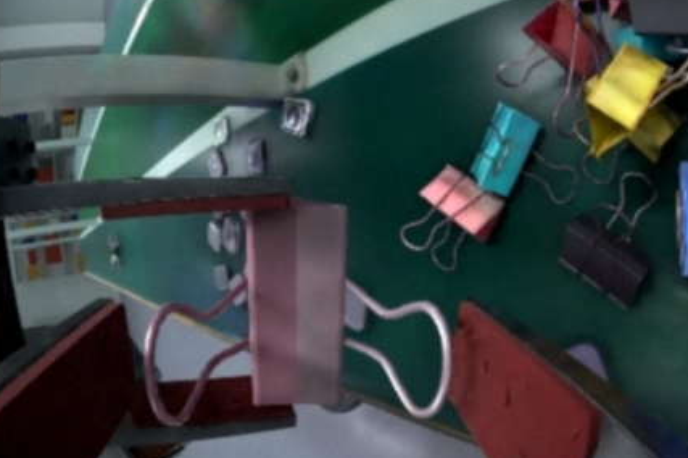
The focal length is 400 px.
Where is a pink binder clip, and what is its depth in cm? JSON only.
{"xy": [303, 284], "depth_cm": 9.6}
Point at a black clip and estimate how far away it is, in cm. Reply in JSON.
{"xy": [653, 18], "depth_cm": 8.8}
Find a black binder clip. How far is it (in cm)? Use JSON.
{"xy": [606, 249], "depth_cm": 16.3}
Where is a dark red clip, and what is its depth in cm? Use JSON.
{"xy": [547, 29], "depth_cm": 14.7}
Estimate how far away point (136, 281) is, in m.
1.300
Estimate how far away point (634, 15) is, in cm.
9.4
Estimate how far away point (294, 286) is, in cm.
9.6
